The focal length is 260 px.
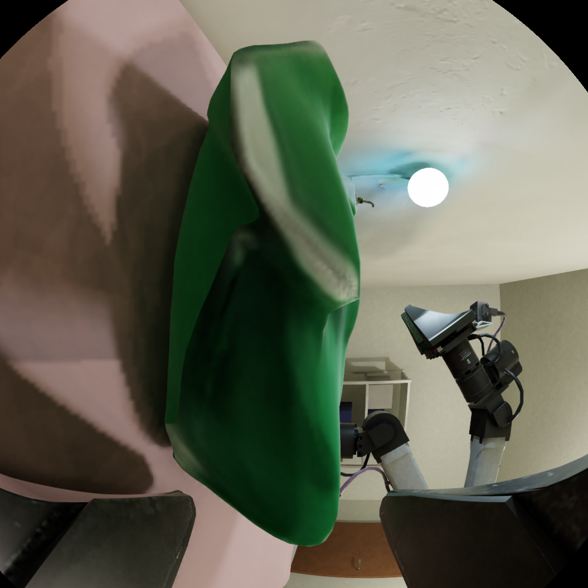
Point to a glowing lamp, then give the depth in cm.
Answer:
[426,191], 36.0 cm

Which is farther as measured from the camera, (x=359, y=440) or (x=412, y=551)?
(x=359, y=440)

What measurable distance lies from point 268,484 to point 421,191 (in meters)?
0.429

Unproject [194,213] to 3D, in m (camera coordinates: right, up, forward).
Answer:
(-0.031, 0.026, 0.076)

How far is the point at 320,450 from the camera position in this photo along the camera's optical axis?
0.219 feet

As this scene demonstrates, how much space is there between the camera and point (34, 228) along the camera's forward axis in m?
0.039

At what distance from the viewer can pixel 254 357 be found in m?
0.066

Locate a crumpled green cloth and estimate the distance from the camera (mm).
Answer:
[265,409], 65 mm

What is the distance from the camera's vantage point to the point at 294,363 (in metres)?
0.068

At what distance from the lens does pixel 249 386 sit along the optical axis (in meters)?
0.066

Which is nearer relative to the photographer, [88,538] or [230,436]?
[88,538]

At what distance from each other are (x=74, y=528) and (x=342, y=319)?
109 millimetres

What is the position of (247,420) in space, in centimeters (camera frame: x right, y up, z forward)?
(-1.2, -3.4, 6.4)

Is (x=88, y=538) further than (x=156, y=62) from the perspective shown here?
No

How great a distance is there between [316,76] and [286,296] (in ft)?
0.283

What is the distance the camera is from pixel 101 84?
5.0 cm

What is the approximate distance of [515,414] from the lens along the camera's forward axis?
0.279m

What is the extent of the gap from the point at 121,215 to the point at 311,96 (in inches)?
2.92

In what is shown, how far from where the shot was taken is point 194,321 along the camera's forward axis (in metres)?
0.060
